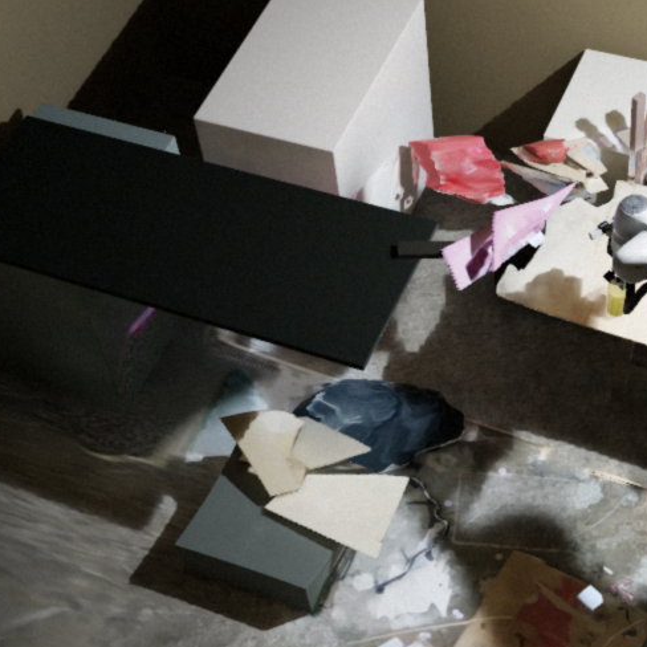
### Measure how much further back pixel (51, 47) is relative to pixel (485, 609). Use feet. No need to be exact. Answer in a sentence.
Along the depth axis, pixel (51, 47) lies beyond pixel (485, 609) by 2 feet.

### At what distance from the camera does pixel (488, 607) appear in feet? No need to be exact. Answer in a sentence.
Seen from the camera, pixel (488, 607) lies at a depth of 14 feet.

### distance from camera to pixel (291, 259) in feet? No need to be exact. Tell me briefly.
Pixel (291, 259) sits 14 feet from the camera.

